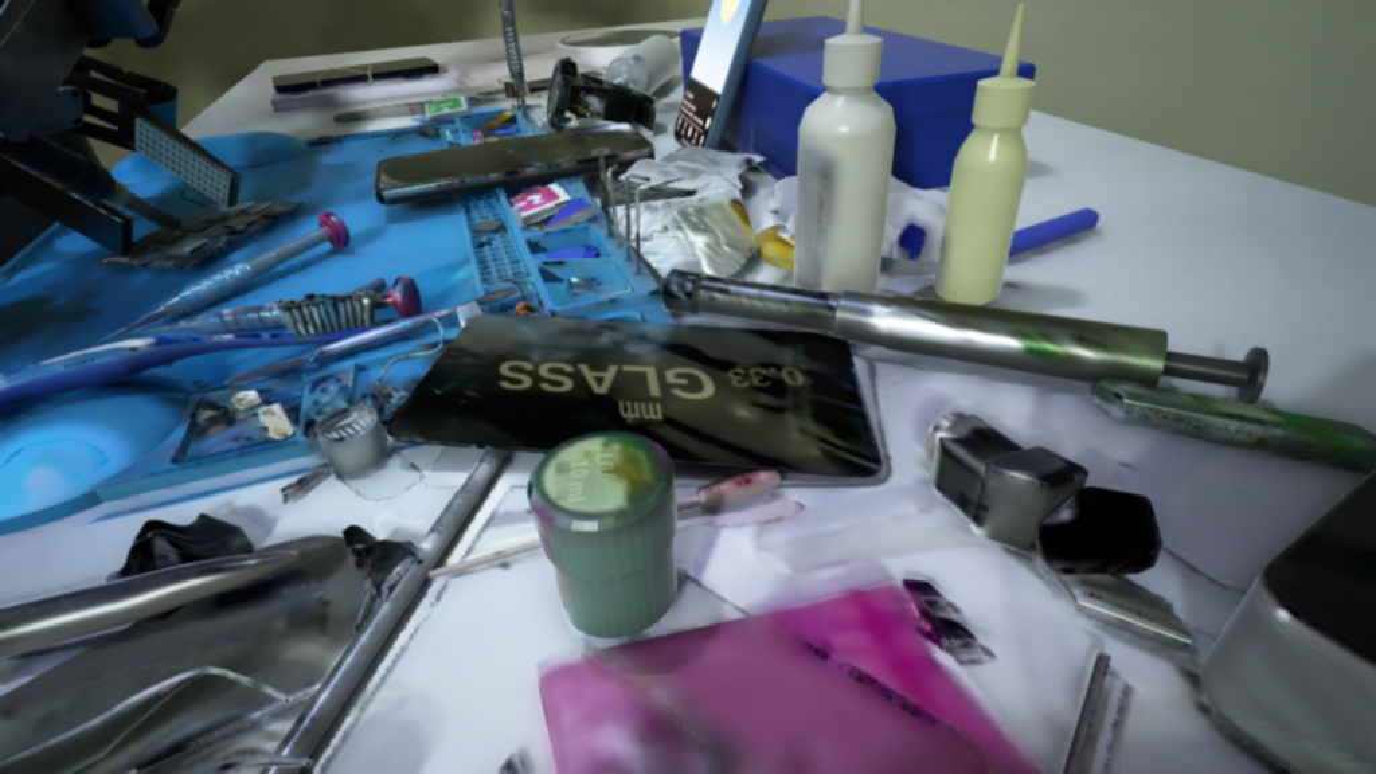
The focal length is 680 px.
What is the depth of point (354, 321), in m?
0.271
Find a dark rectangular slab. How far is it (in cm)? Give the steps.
Location: (333, 81)
Edge pixels: (273, 85), (437, 63)
Size in the image = √((437 − 273)² + (85 − 63)²) = 165 px
True size ≈ 16.3 cm
Depth = focal length × true size / size in the image = 680 × 16.3 / 165 = 67.2 cm
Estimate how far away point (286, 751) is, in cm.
13.5
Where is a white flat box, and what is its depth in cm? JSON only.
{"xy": [441, 78], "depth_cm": 72.0}
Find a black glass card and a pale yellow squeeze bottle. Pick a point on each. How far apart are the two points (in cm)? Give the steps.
Black glass card: pixel (816, 382), depth ≈ 23.1 cm
Pale yellow squeeze bottle: pixel (985, 160), depth ≈ 24.6 cm
Offset in the image plane ≈ 10.2 cm
Depth offset = 24.6 − 23.1 = 1.5 cm
Straight-line distance = √(offset in the image plane² + depth offset²) = √(10.2² + 1.5²) = 10.3 cm
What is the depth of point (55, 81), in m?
0.262
